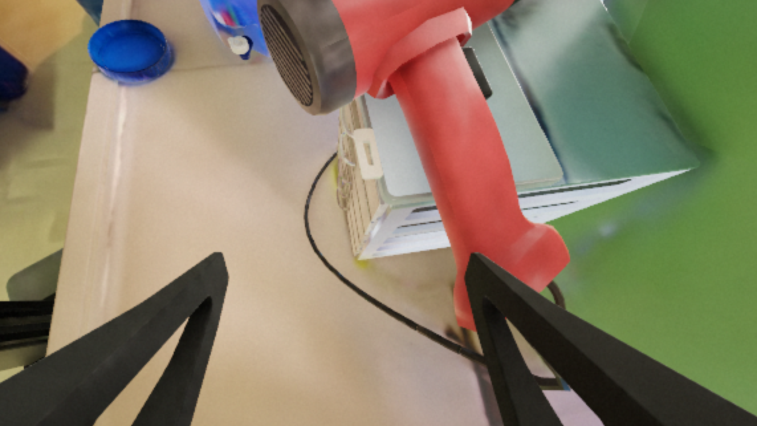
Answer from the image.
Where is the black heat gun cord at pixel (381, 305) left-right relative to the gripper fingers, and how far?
Right by 3.2 cm.
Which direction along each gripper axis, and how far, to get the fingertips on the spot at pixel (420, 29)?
Right by 3.9 cm, then up by 6.9 cm, then forward by 9.6 cm.
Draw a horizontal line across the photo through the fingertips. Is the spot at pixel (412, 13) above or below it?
Above.
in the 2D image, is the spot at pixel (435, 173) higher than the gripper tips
Yes.
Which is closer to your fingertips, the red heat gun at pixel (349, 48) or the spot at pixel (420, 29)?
The red heat gun at pixel (349, 48).
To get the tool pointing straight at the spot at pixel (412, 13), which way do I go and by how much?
Right by 3.4 cm, then up by 7.6 cm.
